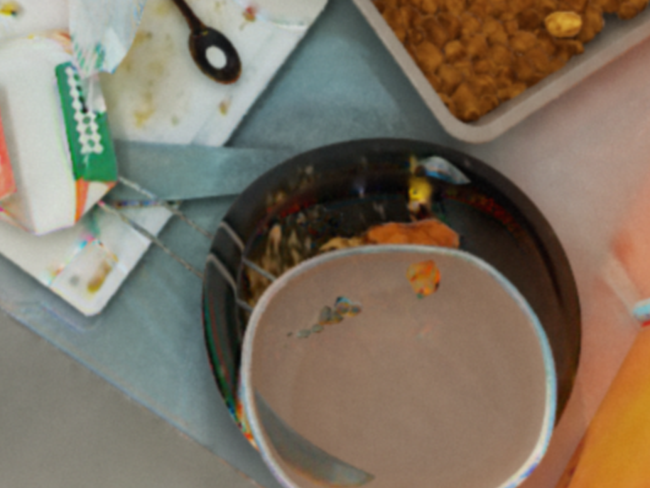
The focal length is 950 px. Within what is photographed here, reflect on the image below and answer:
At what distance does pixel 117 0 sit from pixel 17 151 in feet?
0.46

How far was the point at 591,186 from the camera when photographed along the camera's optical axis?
857 mm

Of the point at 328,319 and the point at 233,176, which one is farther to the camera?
the point at 233,176

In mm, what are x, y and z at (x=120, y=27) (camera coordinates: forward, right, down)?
(701, -153, -162)

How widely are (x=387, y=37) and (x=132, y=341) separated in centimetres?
32.4

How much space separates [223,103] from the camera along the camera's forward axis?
0.78 metres

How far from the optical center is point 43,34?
75.4 cm

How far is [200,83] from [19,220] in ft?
0.61

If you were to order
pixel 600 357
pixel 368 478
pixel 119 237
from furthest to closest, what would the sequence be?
pixel 600 357 > pixel 119 237 > pixel 368 478

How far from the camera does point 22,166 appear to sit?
718 mm

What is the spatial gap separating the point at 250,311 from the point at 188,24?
0.831ft

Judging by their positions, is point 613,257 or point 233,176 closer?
point 233,176

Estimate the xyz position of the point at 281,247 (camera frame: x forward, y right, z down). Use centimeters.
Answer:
(74.2, -3.4, 0.2)

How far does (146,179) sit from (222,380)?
0.18 metres

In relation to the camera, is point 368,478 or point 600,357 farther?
point 600,357

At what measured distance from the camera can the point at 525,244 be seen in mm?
766

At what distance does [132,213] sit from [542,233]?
326mm

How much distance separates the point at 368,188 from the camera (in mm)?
768

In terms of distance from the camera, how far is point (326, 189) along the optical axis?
0.76 meters

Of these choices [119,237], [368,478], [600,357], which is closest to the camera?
[368,478]

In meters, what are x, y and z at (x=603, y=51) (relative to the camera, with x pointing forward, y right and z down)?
(0.837, 0.245, -0.169)

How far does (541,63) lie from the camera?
0.85 metres

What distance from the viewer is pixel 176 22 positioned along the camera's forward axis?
0.79 m
